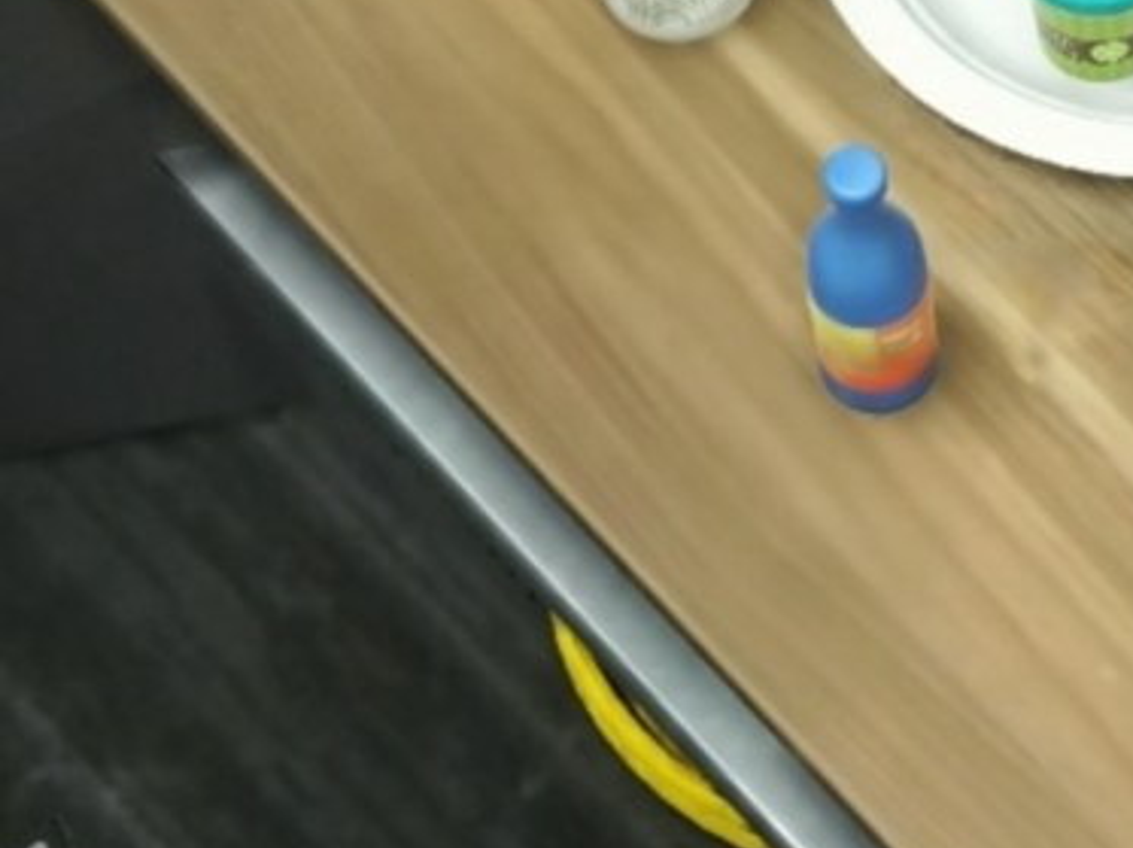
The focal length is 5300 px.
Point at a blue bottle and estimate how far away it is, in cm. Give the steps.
Pixel: (873, 265)
Edges: (808, 287), (929, 271)
Span in the image = sqrt((929 - 808)^2 + (287 - 271)^2) = 122 px
Physical span ≈ 3.2 cm
Distance from the camera = focal length * physical span / span in the image = 5300 * 3.2 / 122 = 139.0 cm
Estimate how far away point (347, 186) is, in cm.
150.1
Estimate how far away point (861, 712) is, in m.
1.415
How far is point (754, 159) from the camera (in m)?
1.500
